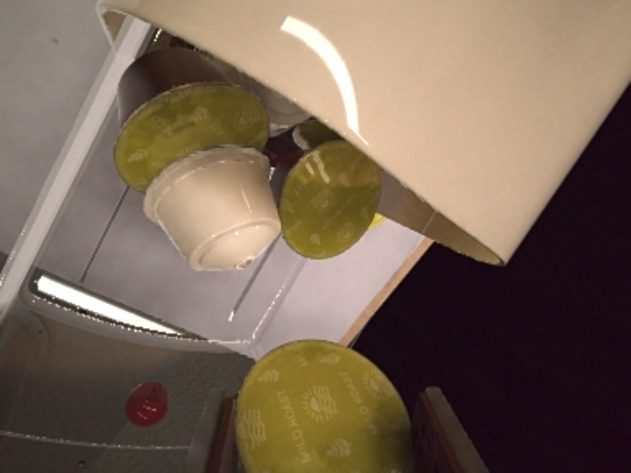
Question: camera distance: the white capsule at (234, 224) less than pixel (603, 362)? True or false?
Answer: true

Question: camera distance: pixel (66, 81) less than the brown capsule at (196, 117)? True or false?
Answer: false

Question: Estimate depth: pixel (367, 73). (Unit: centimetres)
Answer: 4.7 centimetres

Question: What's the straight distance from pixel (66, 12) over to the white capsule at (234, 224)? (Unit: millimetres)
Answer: 178 millimetres

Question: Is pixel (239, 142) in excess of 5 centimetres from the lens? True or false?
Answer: true

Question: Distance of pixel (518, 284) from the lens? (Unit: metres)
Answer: 1.082 metres

